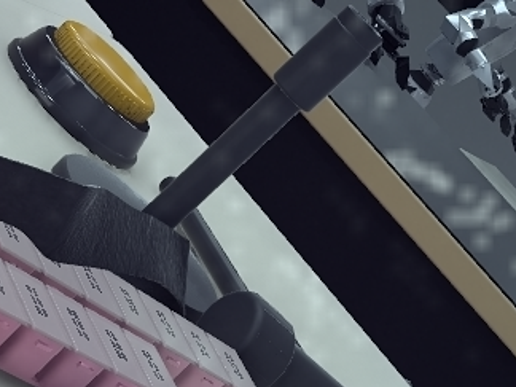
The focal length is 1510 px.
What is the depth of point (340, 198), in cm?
161.3
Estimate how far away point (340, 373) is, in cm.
80.1
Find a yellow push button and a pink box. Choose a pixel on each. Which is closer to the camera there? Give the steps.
Yellow push button: pixel (105, 112), depth ≈ 72.4 cm
Pink box: pixel (102, 363), depth ≈ 46.4 cm
Compare the depths: 46.4 < 72.4
Closer to the camera: pink box
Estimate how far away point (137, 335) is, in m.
0.520
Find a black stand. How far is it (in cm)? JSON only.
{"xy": [218, 163], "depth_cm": 64.1}
